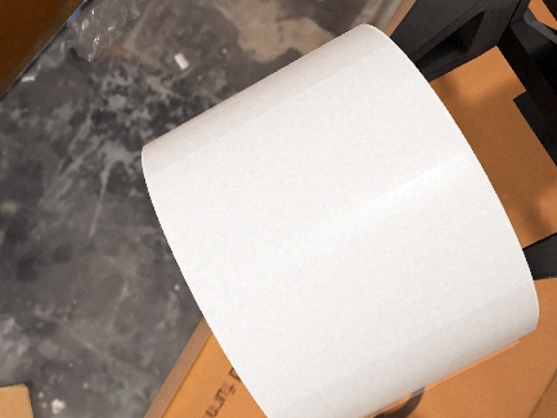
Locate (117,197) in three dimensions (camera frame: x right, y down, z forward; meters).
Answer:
(-0.258, -0.019, 1.131)

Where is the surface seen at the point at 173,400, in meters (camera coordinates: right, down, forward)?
(-0.058, 0.106, 0.391)

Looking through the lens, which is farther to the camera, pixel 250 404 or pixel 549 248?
pixel 250 404

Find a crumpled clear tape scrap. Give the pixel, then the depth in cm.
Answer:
[109, 28], 113.3 cm

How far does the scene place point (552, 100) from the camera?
0.238 m

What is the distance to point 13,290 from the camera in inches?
44.66

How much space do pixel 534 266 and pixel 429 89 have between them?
6.0 centimetres

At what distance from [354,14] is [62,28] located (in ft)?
1.545

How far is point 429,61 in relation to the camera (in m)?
0.239

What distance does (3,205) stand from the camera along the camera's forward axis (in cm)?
113.8

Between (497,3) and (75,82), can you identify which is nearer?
(497,3)

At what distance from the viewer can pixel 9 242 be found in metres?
1.136

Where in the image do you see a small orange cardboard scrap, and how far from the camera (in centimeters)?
[9,407], 112.0 centimeters

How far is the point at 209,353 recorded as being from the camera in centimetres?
38.8

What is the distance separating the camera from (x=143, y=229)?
1.128 m

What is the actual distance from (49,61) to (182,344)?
50.6 centimetres

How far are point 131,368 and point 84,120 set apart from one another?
0.406m

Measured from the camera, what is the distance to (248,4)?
1129 millimetres

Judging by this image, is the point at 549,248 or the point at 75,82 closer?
the point at 549,248
